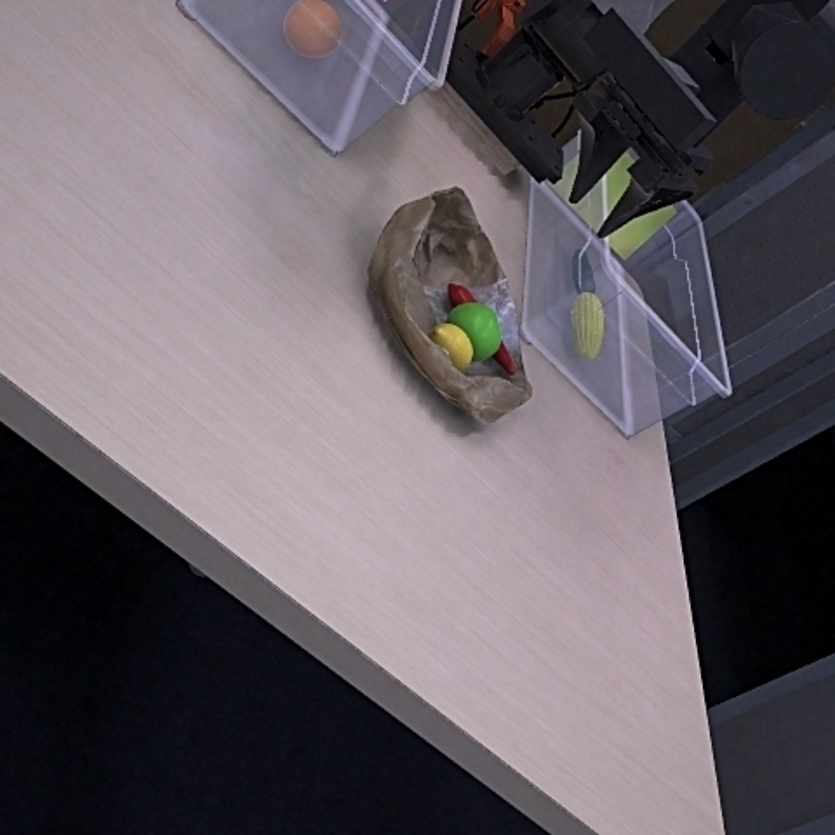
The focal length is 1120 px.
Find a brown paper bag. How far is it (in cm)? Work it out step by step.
Pixel: (400, 277)
Endpoints: (404, 203), (497, 420)
Apparent size = √((497 - 404)² + (420 - 203)²) = 236 px
True size ≈ 17.4 cm
Distance from the camera = focal length · true size / apparent size = 1120 · 17.4 / 236 = 82.6 cm
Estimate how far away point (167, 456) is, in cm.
56.7
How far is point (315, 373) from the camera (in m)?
0.704
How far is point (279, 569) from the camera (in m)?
0.588
